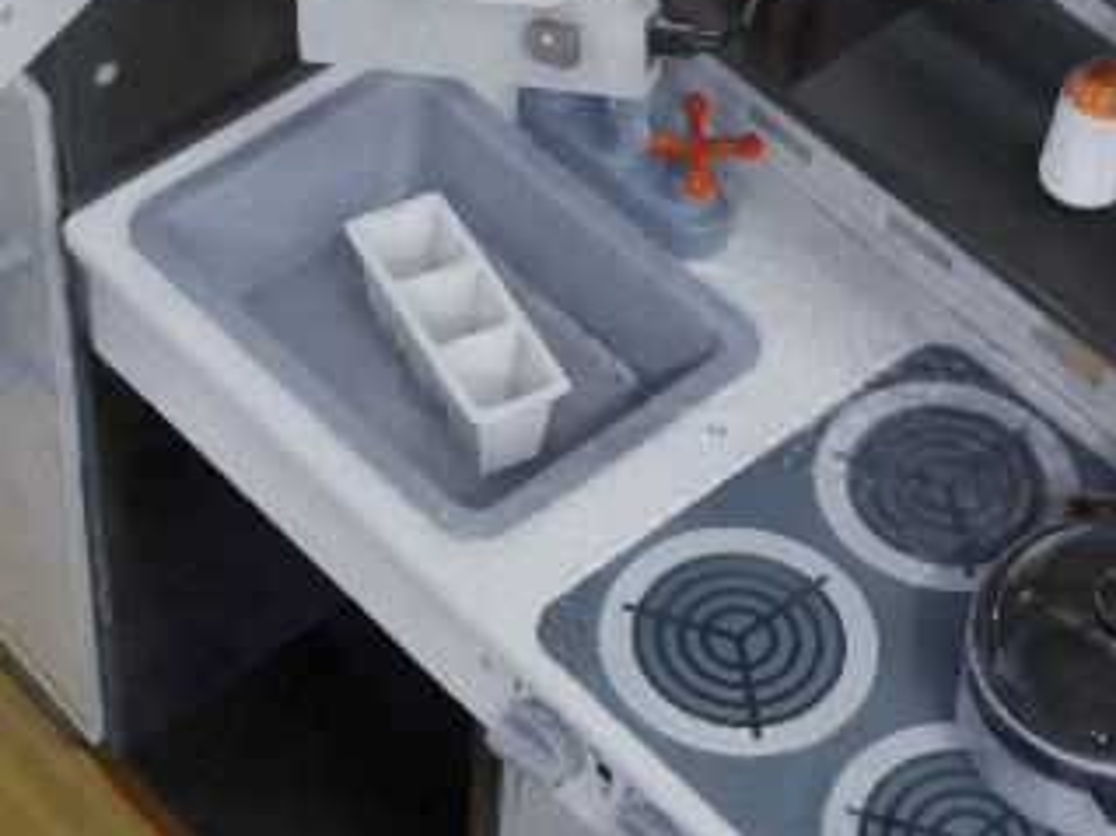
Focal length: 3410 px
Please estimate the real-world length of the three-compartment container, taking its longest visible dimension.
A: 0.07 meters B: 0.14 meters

B

